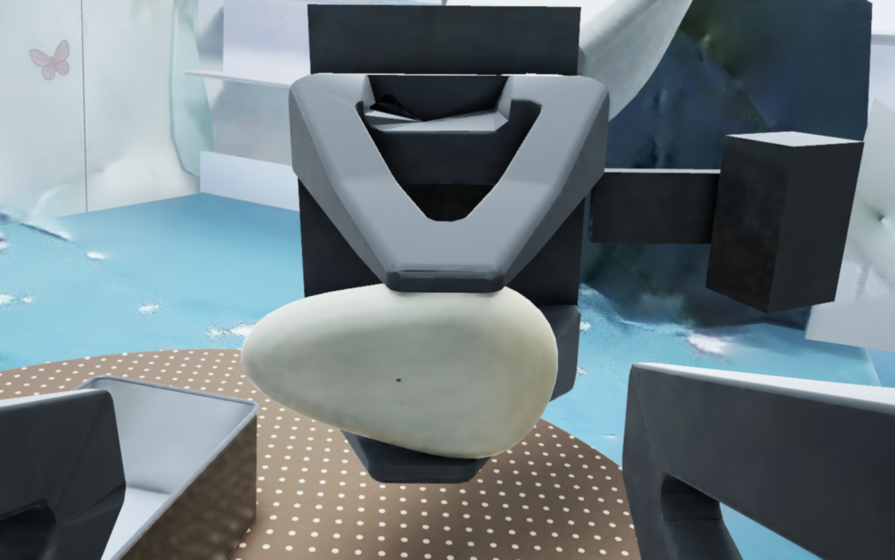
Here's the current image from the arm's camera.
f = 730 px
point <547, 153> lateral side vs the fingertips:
right
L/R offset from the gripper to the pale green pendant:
0.5 centimeters left
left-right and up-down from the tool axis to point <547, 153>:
2.6 centimeters right, 2.5 centimeters up
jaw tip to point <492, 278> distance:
2.4 centimeters
